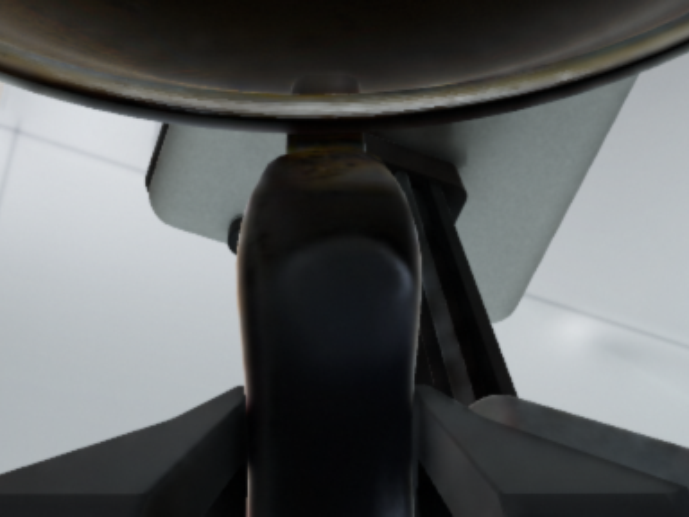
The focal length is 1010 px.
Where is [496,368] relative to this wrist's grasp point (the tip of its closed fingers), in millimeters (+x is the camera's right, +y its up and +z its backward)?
(113, -54, -568)

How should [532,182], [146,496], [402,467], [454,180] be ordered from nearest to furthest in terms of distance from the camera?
[146,496] → [402,467] → [454,180] → [532,182]

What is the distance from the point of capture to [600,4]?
25.1 cm

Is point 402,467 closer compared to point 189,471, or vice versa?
point 189,471

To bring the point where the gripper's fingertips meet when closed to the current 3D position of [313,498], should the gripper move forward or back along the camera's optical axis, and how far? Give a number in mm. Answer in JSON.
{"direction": "back", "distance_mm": 28}

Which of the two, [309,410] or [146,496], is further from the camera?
[309,410]

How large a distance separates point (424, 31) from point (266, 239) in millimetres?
127

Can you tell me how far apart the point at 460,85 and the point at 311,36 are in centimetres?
9.6

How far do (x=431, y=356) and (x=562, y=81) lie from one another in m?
0.574

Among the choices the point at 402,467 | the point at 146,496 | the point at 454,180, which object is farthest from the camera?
the point at 454,180

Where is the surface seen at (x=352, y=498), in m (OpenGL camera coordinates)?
(0.001, -0.034, -0.142)

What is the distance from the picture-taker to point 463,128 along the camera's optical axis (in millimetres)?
1117

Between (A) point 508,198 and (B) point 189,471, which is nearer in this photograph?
(B) point 189,471

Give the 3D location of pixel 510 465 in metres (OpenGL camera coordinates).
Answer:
(0.017, -0.021, -0.104)

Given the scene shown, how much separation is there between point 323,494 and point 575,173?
3.459 ft

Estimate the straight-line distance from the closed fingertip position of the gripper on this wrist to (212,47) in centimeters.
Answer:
12.8

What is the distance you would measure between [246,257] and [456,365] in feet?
1.880

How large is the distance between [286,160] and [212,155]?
0.947 metres

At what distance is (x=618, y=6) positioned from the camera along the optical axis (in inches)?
9.58

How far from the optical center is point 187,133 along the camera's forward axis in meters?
1.106

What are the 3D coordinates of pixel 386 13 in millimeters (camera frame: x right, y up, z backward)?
(12, 68, -279)

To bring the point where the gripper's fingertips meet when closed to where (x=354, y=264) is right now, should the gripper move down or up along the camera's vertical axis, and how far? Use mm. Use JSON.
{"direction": "up", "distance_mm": 26}

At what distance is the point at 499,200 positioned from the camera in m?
1.161

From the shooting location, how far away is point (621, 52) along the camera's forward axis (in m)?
0.187

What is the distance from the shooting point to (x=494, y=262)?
1.198 m

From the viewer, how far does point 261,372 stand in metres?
0.151

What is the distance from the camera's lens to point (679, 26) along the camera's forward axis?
189 millimetres
